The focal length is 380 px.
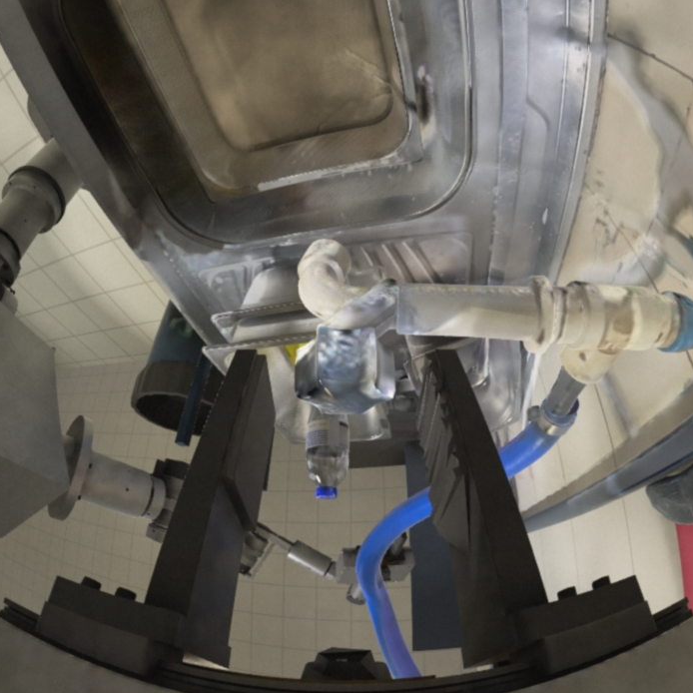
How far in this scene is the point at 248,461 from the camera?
0.289ft

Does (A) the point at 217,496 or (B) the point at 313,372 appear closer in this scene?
(A) the point at 217,496

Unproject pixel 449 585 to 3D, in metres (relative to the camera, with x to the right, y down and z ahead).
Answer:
(0.277, 0.646, 0.849)

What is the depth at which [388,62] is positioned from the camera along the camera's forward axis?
0.331 meters

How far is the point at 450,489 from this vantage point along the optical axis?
8.0cm

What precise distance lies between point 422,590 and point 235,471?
3.380 ft

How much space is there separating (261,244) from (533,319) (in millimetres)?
388

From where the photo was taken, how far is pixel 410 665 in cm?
21.4

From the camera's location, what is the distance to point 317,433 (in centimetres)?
53.2

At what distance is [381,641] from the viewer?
24.0 cm

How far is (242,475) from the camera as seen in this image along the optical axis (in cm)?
8.2

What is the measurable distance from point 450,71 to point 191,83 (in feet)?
0.973

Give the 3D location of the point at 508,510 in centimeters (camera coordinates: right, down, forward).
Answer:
(3.3, 3.4, 6.7)

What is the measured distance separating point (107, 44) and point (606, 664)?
20.01 inches

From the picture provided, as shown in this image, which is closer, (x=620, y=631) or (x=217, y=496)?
(x=620, y=631)

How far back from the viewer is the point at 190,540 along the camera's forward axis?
0.061m

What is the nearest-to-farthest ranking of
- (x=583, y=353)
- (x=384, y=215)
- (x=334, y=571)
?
(x=583, y=353)
(x=384, y=215)
(x=334, y=571)

